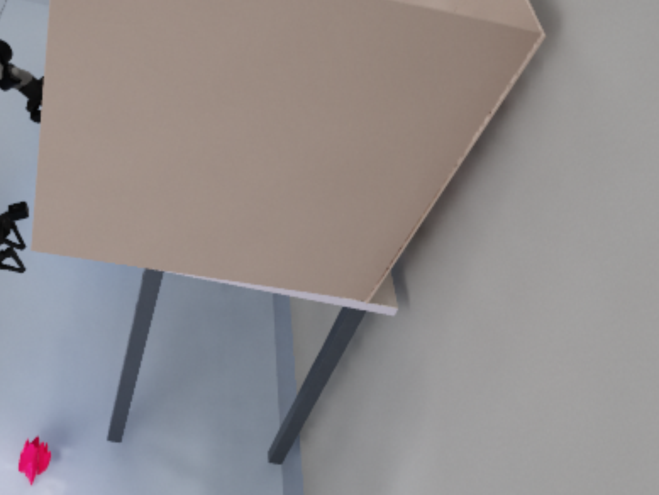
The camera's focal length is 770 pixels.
### Guess how far the surface at <531, 385> is from the lens.
A. 2.2 m
B. 1.2 m
B

### the depth at the surface at <415, 428>?
A. 1.5 m
B. 2.5 m
A

### I'm trying to figure out if the surface at <400, 470> or the surface at <507, 422> is closer to the camera. Which?
A. the surface at <507, 422>
B. the surface at <400, 470>
A

### Which one's nearer, the surface at <580, 297> or the surface at <424, 409>?
A. the surface at <580, 297>
B. the surface at <424, 409>
A

### Quick sanity check: the surface at <631, 278> more than 2 m out from the camera?
A. Yes
B. No
B

### Distance of the surface at <415, 428> relative to the surface at <580, 297> (m)? Round it.
0.5 m

